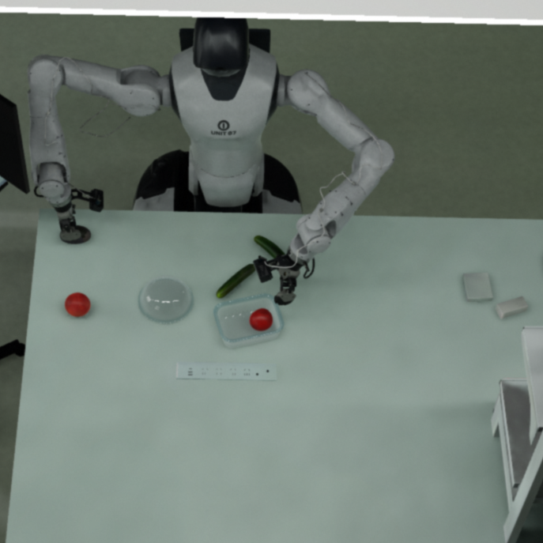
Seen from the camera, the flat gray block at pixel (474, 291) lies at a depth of 4.59 metres.
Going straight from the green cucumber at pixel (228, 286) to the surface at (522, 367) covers 0.92 metres.
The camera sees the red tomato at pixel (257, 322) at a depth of 4.44 metres.
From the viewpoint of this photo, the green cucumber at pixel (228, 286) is 4.54 metres away.
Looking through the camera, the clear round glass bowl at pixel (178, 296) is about 4.47 metres away.
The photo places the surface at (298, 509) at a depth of 4.15 metres.
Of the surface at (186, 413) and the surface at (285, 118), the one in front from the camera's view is the surface at (186, 413).
